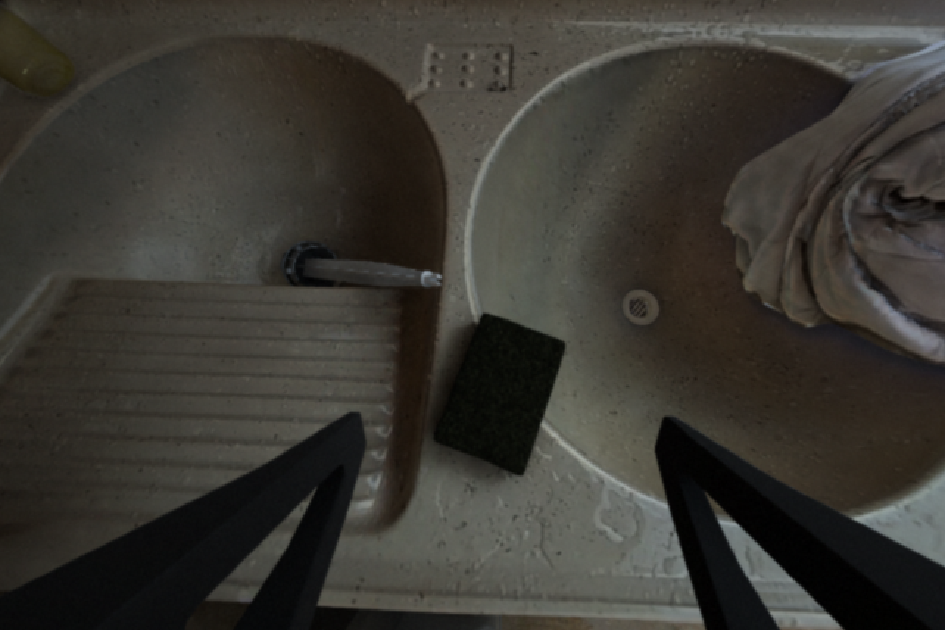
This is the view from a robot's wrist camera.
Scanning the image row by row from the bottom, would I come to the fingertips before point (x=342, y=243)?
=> yes
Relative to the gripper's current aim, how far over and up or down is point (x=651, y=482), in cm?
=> 13.1 to the right, 20.7 down
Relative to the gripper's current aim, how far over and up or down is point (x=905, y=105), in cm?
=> 30.8 to the right, 9.6 up
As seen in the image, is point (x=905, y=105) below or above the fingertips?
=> above
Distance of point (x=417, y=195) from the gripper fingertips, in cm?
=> 44.4
